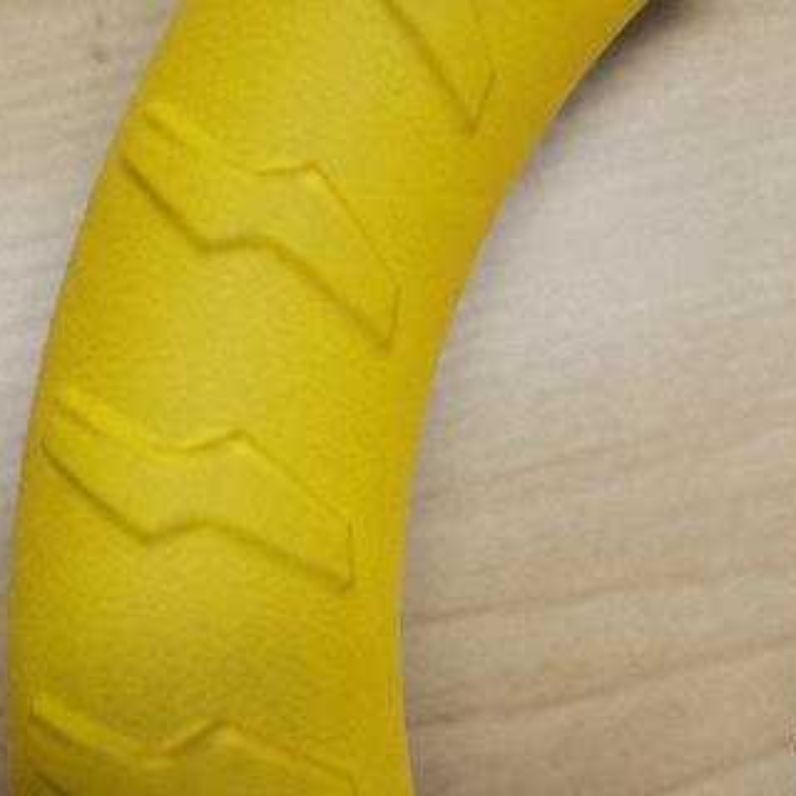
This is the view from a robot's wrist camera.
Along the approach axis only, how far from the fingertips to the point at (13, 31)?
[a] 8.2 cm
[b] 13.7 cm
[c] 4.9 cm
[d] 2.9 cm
a
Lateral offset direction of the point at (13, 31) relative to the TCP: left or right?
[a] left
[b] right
a
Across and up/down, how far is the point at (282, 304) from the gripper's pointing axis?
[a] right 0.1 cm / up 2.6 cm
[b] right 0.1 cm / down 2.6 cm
a
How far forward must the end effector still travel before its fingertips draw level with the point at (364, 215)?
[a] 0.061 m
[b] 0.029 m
b
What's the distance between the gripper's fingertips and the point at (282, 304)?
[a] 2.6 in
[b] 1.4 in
b
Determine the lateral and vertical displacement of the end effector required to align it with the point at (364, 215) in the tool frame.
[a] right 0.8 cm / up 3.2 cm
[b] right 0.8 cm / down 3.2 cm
a
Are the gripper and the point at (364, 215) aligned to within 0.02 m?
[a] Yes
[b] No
b
